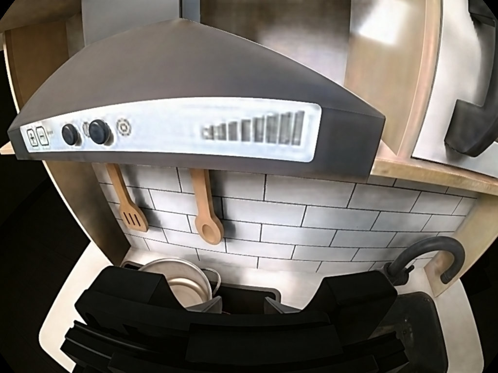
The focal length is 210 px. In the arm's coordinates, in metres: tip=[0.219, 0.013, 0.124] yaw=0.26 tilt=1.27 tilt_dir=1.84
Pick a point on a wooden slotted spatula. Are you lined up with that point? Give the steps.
Wooden slotted spatula: pixel (128, 214)
Spot straight below the gripper: (244, 336)
Error right in the picture ≈ -0.160 m
Error up in the picture ≈ 0.115 m
Picture right, in the arm's axes = (cos(yaw), sin(yaw)) = (cos(0.26), sin(0.26)) = (0.966, 0.257)
Picture up, in the arm's axes = (-sin(yaw), cos(yaw)) = (-0.257, 0.966)
Move = error right · picture right + error up · picture up = -0.160 · (0.966, 0.257) + 0.115 · (-0.257, 0.966) = (-0.184, 0.070) m
Target = tip + move = (0.219, 0.013) + (-0.184, 0.070) = (0.035, 0.083) m
Length of the move = √((-0.184)² + 0.070²) = 0.197 m
Lined up (within 0.02 m)? 0.197 ≥ 0.02, so no
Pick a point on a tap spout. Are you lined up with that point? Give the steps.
Tap spout: pixel (458, 259)
Spot straight below the gripper: (244, 336)
Error right in the picture ≈ 0.301 m
Error up in the picture ≈ 0.013 m
Picture right, in the arm's axes = (cos(yaw), sin(yaw)) = (cos(0.26), sin(0.26)) = (0.966, 0.257)
Picture up, in the arm's axes = (-sin(yaw), cos(yaw)) = (-0.257, 0.966)
Move = error right · picture right + error up · picture up = 0.301 · (0.966, 0.257) + 0.013 · (-0.257, 0.966) = (0.287, 0.090) m
Target = tip + move = (0.219, 0.013) + (0.287, 0.090) = (0.506, 0.103) m
Length of the move = √(0.287² + 0.090²) = 0.301 m
Lined up (within 0.02 m)? 0.301 ≥ 0.02, so no
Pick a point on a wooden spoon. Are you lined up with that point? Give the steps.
Wooden spoon: pixel (214, 227)
Spot straight below the gripper: (244, 336)
Error right in the picture ≈ -0.034 m
Error up in the picture ≈ 0.096 m
Picture right, in the arm's axes = (cos(yaw), sin(yaw)) = (cos(0.26), sin(0.26)) = (0.966, 0.257)
Picture up, in the arm's axes = (-sin(yaw), cos(yaw)) = (-0.257, 0.966)
Move = error right · picture right + error up · picture up = -0.034 · (0.966, 0.257) + 0.096 · (-0.257, 0.966) = (-0.058, 0.084) m
Target = tip + move = (0.219, 0.013) + (-0.058, 0.084) = (0.161, 0.097) m
Length of the move = √((-0.058)² + 0.084²) = 0.102 m
Lined up (within 0.02 m)? 0.102 ≥ 0.02, so no
